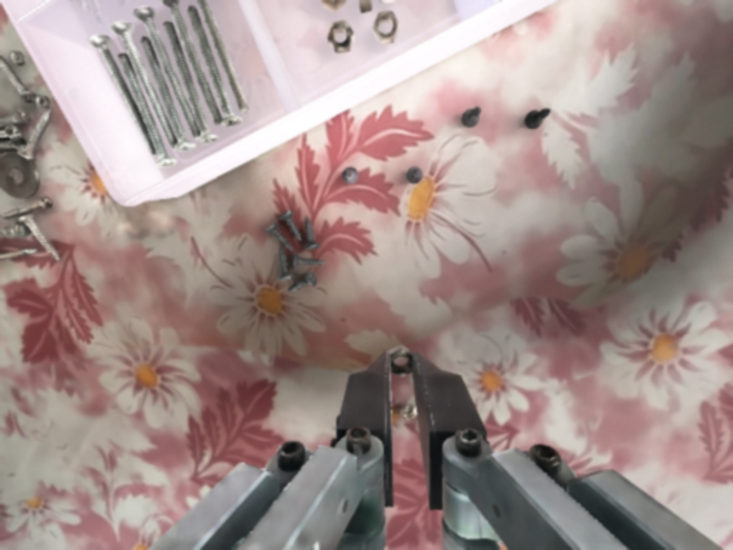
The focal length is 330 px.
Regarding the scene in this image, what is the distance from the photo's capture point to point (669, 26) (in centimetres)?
14.1

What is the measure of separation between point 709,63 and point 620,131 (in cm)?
4.2

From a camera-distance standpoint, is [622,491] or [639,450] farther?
[639,450]

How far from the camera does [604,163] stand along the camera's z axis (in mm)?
153

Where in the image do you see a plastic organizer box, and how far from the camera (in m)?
[288, 68], 0.151 m

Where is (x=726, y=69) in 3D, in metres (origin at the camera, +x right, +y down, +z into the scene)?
(0.155, -0.089, 0.143)

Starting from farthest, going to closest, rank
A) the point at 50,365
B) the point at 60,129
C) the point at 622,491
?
the point at 50,365 → the point at 60,129 → the point at 622,491

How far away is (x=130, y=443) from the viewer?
0.653 feet

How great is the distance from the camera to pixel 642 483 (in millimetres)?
183

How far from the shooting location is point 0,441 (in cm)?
20.5

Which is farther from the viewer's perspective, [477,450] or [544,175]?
[544,175]

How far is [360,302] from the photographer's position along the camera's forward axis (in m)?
0.173

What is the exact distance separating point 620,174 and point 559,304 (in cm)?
6.6

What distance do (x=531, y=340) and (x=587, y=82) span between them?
12.2 centimetres

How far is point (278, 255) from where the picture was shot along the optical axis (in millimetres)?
171

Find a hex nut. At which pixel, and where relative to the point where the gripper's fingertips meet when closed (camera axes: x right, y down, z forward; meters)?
[375, 29], offset (-0.010, -0.138, 0.005)

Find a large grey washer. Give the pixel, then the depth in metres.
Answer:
(30, 179), 0.169 metres

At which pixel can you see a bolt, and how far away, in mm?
(169, 105), 152 mm

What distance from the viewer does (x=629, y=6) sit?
0.461 ft

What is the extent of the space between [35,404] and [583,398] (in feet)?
1.030

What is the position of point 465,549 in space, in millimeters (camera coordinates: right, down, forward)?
(19, 52, 63)
